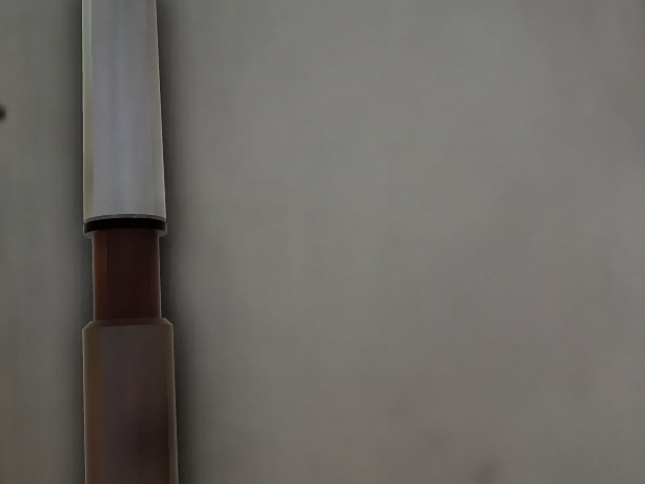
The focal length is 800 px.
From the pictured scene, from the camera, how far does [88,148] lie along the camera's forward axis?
12.8 centimetres

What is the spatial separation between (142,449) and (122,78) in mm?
59

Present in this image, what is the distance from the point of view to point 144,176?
5.00 inches

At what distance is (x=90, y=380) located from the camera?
0.401ft

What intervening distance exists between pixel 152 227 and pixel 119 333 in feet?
0.058

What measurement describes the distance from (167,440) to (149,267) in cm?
2.7

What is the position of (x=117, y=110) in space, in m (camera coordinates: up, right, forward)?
(0.021, -0.033, 0.127)

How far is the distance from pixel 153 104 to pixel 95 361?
0.043 m

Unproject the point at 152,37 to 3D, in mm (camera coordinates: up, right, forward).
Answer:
(34, -29, 133)

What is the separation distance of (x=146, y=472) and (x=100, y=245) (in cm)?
3.6

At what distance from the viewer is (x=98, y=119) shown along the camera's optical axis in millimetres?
127

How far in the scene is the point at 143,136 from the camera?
0.128 metres

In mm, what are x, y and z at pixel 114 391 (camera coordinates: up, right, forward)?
(-23, -32, 120)

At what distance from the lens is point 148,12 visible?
13.3 cm

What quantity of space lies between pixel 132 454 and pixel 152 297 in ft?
0.080

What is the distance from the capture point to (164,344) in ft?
0.411

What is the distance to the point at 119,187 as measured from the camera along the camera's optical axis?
12.5 centimetres

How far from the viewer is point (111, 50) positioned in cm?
12.8
